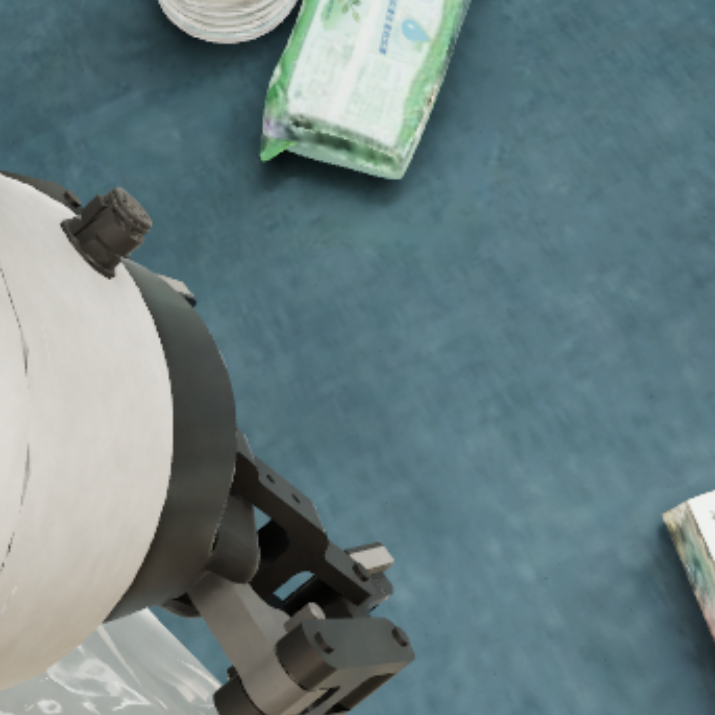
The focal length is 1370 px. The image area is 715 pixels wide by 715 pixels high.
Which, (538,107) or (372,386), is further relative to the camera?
(538,107)

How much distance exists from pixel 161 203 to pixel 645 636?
29.8cm

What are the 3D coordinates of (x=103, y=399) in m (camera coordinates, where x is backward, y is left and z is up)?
(-0.190, 0.035, -0.006)

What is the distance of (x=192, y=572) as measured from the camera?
263 mm

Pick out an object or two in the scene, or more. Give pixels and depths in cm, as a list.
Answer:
- green wet wipes pack [376,82]: 63.4 cm

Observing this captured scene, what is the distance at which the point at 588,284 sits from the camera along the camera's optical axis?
2.120ft

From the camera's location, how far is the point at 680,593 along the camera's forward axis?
60.7cm

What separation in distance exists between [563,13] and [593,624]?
29.9 cm

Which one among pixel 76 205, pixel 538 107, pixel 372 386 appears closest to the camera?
pixel 76 205

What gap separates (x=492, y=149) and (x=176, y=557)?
0.45 metres

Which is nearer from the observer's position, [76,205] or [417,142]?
[76,205]

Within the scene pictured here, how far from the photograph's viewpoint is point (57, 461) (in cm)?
17.7

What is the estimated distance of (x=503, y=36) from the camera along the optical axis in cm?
68.1

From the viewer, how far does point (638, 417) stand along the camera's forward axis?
0.63 metres

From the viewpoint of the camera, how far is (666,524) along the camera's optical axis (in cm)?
61.3

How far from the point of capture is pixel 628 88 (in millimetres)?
675

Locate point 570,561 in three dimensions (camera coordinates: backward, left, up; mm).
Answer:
(-609, -94, -90)

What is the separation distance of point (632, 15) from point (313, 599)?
1.485 ft
